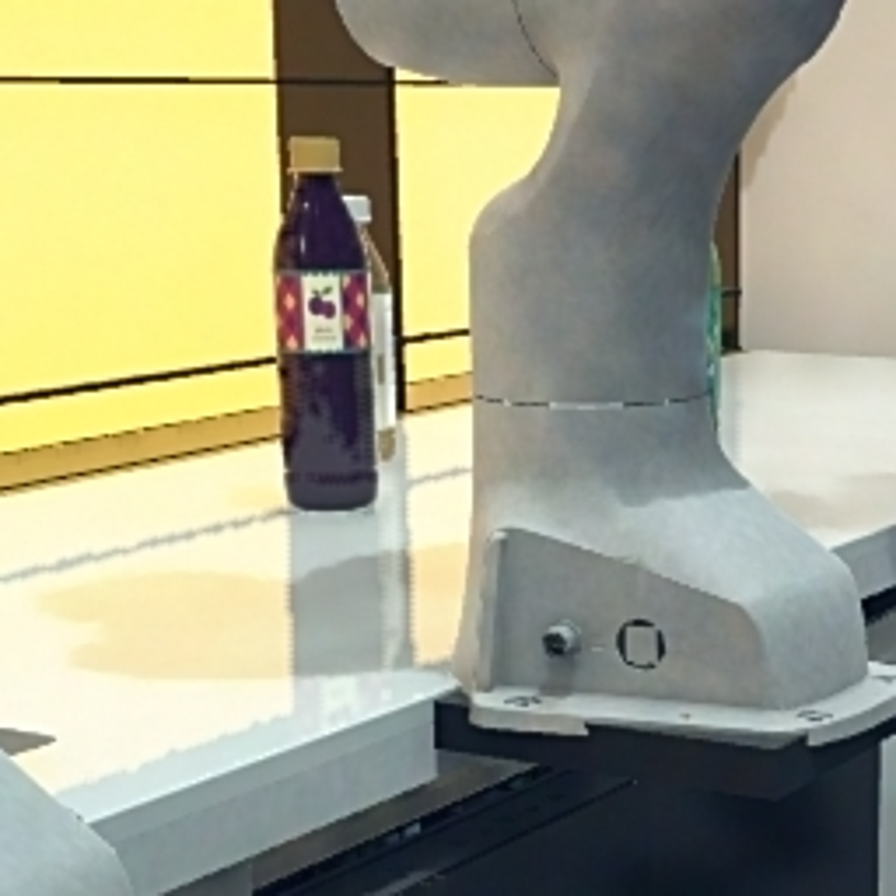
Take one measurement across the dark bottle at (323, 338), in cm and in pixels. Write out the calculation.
Physical size ≈ 21.5 cm
Edge pixels: (314, 172), (334, 513)
Size in the image = √((334 − 314)² + (513 − 172)²) = 342 px
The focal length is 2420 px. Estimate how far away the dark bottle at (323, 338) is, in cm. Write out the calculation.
Distance = focal length × physical size ÷ size in the image = 2420 × 21.5 ÷ 342 = 152.1 cm
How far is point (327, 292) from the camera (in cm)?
152.1
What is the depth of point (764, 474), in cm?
174.2
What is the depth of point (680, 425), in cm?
110.1
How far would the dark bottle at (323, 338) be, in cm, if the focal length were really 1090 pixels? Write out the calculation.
Distance = focal length × physical size ÷ size in the image = 1090 × 21.5 ÷ 342 = 68.5 cm
